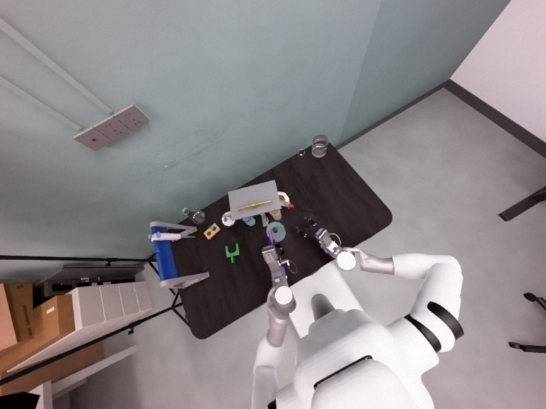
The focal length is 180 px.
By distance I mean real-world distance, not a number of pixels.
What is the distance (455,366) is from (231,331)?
1653mm

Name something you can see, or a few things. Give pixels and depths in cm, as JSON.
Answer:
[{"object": "clear conical flask", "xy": [200, 217], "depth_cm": 105.6}, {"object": "grey stand", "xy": [243, 199], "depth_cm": 85.2}, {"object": "large clear beaker", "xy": [321, 146], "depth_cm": 105.4}]

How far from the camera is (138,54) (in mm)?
598

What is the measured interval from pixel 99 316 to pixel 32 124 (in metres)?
1.313

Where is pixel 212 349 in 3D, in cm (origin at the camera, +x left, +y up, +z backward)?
(50.9, -121.8, -152.6)

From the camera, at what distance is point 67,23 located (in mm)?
483

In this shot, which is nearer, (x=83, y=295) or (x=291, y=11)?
(x=291, y=11)

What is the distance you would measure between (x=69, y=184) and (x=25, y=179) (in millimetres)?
120

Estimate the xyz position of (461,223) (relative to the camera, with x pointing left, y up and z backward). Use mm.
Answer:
(-1605, -161, -1554)

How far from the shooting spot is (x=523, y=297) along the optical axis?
133.9 cm

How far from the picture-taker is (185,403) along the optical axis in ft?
4.705

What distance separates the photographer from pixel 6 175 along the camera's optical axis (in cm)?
68.4

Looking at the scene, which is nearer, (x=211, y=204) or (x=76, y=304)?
(x=211, y=204)

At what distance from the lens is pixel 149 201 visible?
1.176 m

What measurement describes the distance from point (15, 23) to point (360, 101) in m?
1.697

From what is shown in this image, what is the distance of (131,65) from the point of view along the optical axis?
611 mm

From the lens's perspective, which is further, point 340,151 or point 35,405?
point 340,151

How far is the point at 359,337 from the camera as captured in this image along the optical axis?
16.66 inches
